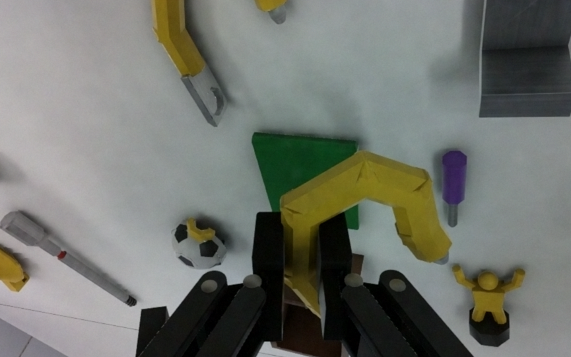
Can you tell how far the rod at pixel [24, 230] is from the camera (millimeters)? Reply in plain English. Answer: I'd estimate 377 mm.
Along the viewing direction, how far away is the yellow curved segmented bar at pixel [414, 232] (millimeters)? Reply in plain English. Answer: I'd say 116 mm.
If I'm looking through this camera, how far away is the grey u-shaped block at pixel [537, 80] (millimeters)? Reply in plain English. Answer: Estimated at 125 mm.
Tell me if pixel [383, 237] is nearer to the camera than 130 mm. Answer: no
